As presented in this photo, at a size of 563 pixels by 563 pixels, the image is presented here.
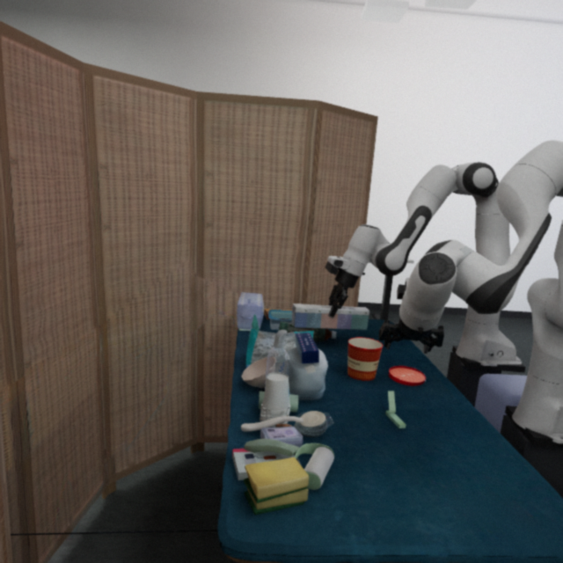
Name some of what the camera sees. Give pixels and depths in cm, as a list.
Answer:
- long box [320,318]: 167.8 cm
- red instant noodle bucket [366,365]: 148.3 cm
- yellow sponge [257,508]: 87.8 cm
- paper cup [274,399]: 117.4 cm
- lint roller [319,462]: 98.1 cm

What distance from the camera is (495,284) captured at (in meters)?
0.920

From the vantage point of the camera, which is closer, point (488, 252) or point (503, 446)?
point (503, 446)

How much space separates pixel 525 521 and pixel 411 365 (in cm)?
76.7

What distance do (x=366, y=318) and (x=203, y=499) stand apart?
43.00 inches

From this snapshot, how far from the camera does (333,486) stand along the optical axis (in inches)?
38.23

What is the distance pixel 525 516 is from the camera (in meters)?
0.923

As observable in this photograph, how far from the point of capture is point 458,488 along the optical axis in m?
0.995

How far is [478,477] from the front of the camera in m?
1.039

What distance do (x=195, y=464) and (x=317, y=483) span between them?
1499 millimetres

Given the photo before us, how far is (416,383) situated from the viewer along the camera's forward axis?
58.59 inches

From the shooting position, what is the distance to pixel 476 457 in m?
1.114

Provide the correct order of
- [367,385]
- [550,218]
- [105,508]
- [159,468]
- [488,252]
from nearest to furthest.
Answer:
[550,218], [367,385], [488,252], [105,508], [159,468]

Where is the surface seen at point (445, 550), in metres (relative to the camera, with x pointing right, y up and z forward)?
(0.286, -0.468, 0.824)

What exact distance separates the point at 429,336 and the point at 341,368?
0.503 m

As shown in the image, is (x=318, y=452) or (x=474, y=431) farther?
(x=474, y=431)

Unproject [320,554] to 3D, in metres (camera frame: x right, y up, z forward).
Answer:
(0.066, -0.462, 0.800)

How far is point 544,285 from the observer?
1.235 m
